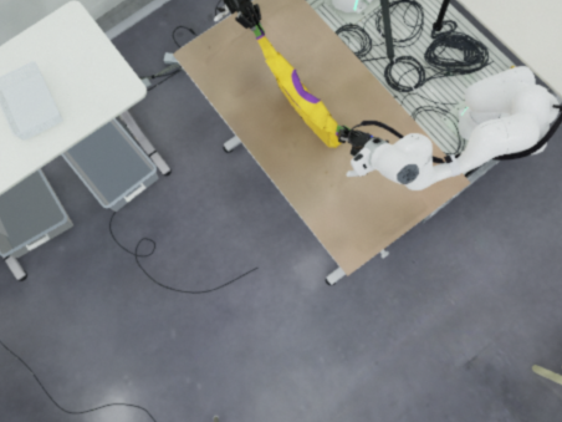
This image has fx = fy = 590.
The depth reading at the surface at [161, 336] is 3.1 m.
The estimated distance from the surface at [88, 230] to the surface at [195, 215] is 0.6 m.
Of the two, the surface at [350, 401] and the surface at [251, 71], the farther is the surface at [350, 401].
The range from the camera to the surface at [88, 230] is 3.3 m.
